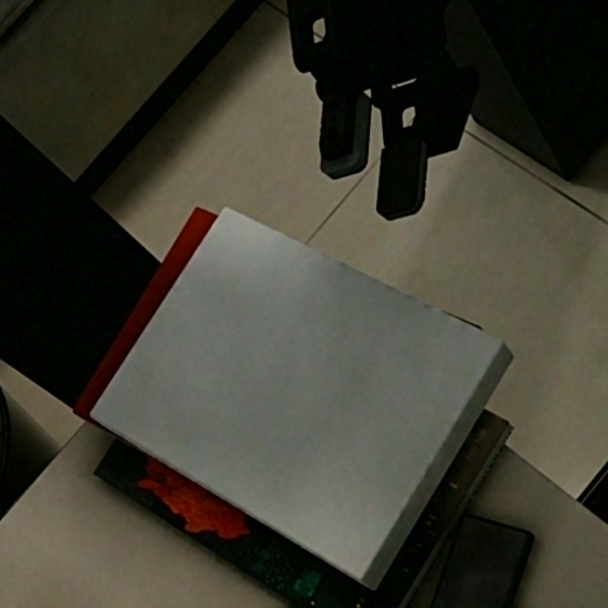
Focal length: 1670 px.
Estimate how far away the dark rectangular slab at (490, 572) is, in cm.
92.3
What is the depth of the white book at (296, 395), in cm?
91.0
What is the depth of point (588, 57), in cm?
169.8
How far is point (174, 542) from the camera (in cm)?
96.1
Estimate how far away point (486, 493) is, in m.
0.905
